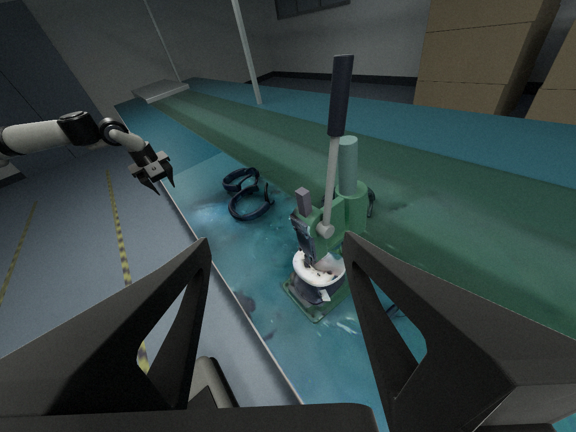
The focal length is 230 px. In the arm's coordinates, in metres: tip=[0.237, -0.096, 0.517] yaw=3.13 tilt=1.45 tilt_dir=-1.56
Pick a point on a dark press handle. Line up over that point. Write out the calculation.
Dark press handle: at (336, 105)
Where the gripper would land: (328, 406)
Offset right in the image: about 0.077 m
Offset up in the image: about 0.207 m
Image right, in the arm's axes = (cos(yaw), sin(yaw)) = (cos(3.13), sin(3.13)) = (-1.000, 0.012)
Image up, in the arm's axes = (-sin(yaw), cos(yaw)) = (-0.012, -1.000)
Move = offset right * image right + offset up * image up = 0.077 * (-1.000, 0.012) + 0.207 * (-0.012, -1.000) = (-0.079, -0.206) m
Target = tip + move = (0.237, -0.096) + (-0.079, -0.206) = (0.158, -0.302) m
Length of the move = sqrt((-0.079)^2 + (-0.206)^2) = 0.221 m
Lined up before the move (within 0.02 m)? 0.221 >= 0.02, so no
